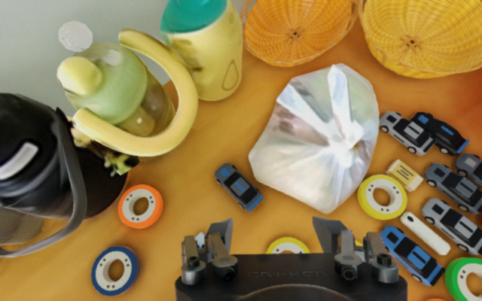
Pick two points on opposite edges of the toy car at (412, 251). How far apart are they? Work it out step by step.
Physical span ≈ 2.8 cm
Opposite edges: (402, 264), (419, 245)
Span in pixels = √((419 - 402)² + (264 - 245)²) = 25 px
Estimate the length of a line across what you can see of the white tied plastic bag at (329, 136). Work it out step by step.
Physical span ≈ 13.3 cm
Opposite edges: (274, 109), (372, 158)
Span in pixels = √((372 - 274)² + (158 - 109)²) = 110 px
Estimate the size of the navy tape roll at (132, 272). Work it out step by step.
Physical span ≈ 5.4 cm
Opposite edges: (91, 271), (139, 271)
Span in pixels = 139 - 91 = 48 px
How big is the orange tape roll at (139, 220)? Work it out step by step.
Physical span ≈ 5.3 cm
Opposite edges: (140, 184), (140, 228)
Span in pixels = 228 - 184 = 44 px
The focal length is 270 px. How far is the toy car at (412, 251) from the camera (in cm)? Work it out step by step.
Depth = focal length × physical span / span in pixels = 270 × 2.8 / 25 = 30.2 cm
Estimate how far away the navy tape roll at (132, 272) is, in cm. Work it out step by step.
Depth = focal length × physical span / span in pixels = 270 × 5.4 / 48 = 30.4 cm
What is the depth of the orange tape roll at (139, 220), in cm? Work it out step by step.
Depth = focal length × physical span / span in pixels = 270 × 5.3 / 44 = 32.5 cm
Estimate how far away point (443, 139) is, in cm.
33.7
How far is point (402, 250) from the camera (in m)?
0.296
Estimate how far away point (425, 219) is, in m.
0.319
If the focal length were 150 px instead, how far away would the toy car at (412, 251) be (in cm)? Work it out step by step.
Depth = focal length × physical span / span in pixels = 150 × 2.8 / 25 = 16.8 cm
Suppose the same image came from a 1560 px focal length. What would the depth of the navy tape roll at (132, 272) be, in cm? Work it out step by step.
Depth = focal length × physical span / span in pixels = 1560 × 5.4 / 48 = 175.5 cm
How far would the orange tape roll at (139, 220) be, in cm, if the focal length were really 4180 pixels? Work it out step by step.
Depth = focal length × physical span / span in pixels = 4180 × 5.3 / 44 = 503.5 cm
